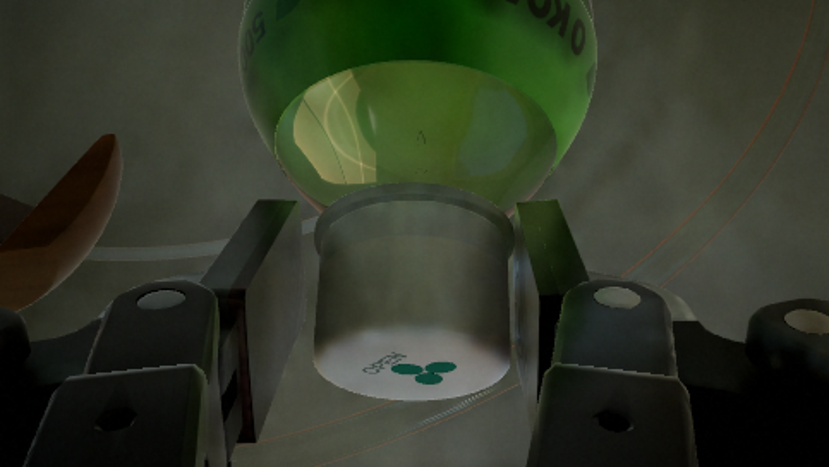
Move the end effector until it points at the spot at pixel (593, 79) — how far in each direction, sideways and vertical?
right by 1.3 inches, up by 1.0 inches
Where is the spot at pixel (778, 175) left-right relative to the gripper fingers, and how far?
right by 3.6 inches
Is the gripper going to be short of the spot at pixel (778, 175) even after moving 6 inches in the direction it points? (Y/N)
N
